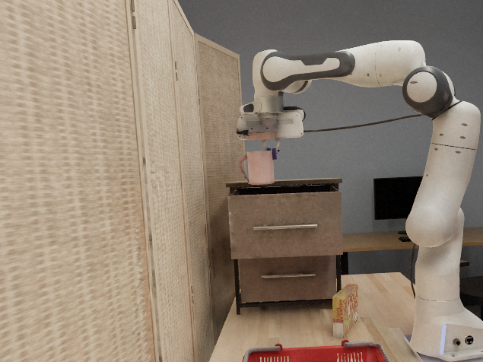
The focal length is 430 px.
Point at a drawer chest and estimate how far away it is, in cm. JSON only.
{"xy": [300, 261], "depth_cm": 151.8}
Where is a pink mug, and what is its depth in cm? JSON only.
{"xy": [256, 163], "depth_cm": 127.3}
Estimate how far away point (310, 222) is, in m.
1.292
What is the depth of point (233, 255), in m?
1.303
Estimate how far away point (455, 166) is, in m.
1.012
